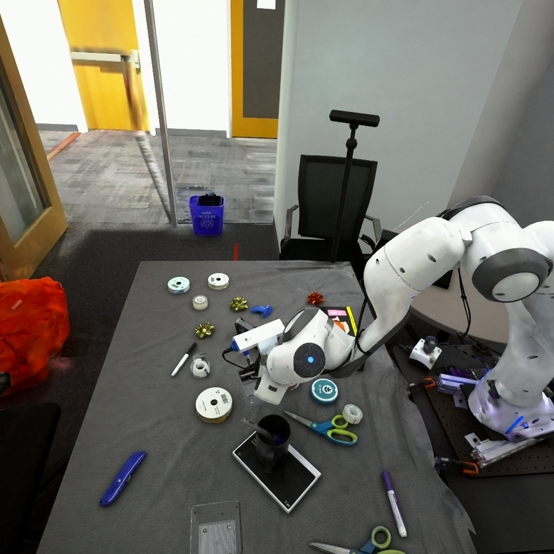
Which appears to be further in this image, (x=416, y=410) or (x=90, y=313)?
(x=90, y=313)

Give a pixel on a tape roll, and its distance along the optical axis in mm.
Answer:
(204, 373), 1112 mm

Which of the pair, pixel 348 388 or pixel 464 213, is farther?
pixel 348 388

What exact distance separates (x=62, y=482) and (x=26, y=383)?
106.8cm

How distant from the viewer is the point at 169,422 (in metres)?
0.999

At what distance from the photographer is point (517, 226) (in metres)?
0.621

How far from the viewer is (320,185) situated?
7.240 feet

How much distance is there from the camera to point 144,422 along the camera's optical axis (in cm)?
99.4

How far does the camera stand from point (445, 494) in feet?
2.918

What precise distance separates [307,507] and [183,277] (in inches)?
36.52

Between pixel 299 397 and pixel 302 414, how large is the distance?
0.054 meters

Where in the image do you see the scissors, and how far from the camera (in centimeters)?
[327, 432], 98.9 centimeters

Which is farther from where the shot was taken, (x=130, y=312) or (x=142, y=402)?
(x=130, y=312)

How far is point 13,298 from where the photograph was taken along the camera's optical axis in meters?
1.930

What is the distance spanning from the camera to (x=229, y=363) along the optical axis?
3.824ft

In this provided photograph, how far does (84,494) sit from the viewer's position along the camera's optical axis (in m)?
0.846

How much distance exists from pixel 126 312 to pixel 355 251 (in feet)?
4.557

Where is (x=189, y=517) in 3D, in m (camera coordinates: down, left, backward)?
(0.535, 0.194, -0.820)

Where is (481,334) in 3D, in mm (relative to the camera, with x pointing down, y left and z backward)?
(214, -760, -1373)

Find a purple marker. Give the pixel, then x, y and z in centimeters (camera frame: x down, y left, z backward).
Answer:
(402, 531), at (55.9, -27.6, -81.0)
